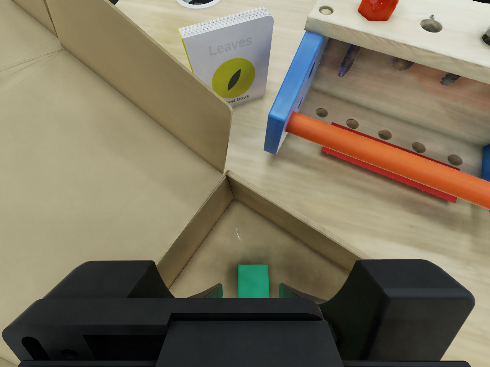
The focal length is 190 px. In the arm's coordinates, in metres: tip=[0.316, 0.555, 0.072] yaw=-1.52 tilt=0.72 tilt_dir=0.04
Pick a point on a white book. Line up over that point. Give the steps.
White book: pixel (244, 49)
Going straight down, the gripper lands at: (250, 282)
Offset right in the image ≈ -0.003 m
Offset up in the image ≈ 0.220 m
Image right, in the arm's axes = (cos(yaw), sin(yaw)) = (cos(-1.52), sin(-1.52)) = (0.051, -0.999)
Image up, in the arm's axes = (-sin(yaw), cos(yaw)) = (0.999, 0.051)
Move = offset right × image right + offset up × image up = -0.003 × (0.051, -0.999) + 0.220 × (0.999, 0.051) = (0.220, 0.014) m
New position = tip + move = (0.316, 0.555) + (0.220, 0.014) = (0.536, 0.569) m
Length of the move = √(0.220² + 0.014²) = 0.220 m
Lined up before the move (within 0.02 m)? 0.220 ≥ 0.02, so no
